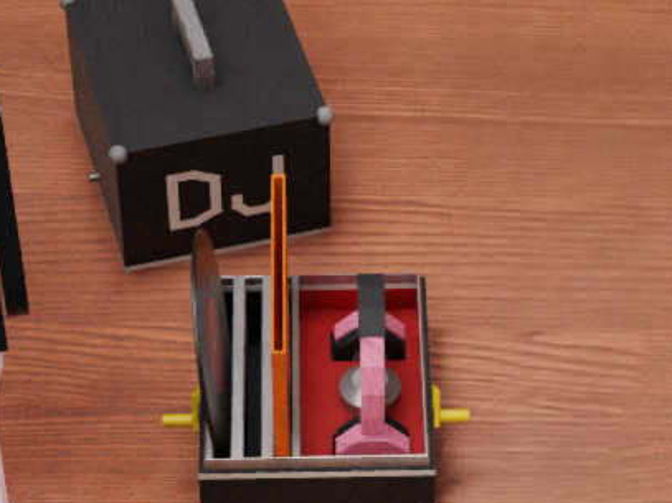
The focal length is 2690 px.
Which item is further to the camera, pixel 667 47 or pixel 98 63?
pixel 667 47

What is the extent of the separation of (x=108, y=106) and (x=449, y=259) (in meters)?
0.247

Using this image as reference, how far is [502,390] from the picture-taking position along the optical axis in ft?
5.572

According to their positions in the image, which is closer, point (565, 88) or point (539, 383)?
point (539, 383)

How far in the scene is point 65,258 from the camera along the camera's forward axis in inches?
70.22

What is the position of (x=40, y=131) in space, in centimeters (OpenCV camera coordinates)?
(-20.4, -8.3, 187.1)

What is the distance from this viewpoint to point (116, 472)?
5.422 ft

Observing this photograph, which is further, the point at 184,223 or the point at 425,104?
the point at 425,104

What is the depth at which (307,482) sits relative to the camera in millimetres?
1592

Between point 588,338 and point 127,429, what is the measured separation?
302mm

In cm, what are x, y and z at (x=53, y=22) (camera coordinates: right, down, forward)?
(-20.3, -16.5, 195.3)

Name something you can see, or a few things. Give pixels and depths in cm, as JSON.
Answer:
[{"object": "sleeve", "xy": [284, 451], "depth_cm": 158.1}, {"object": "case cover", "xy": [212, 83], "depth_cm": 174.1}, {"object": "record", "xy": [213, 297], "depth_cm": 164.1}, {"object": "headphones", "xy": [382, 437], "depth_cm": 160.7}]

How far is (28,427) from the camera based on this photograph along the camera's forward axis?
1679mm

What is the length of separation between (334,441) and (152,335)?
16.1cm

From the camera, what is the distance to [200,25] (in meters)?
1.746

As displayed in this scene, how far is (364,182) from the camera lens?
1.833 m

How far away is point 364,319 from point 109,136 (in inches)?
9.10

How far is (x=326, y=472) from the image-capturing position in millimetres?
1586
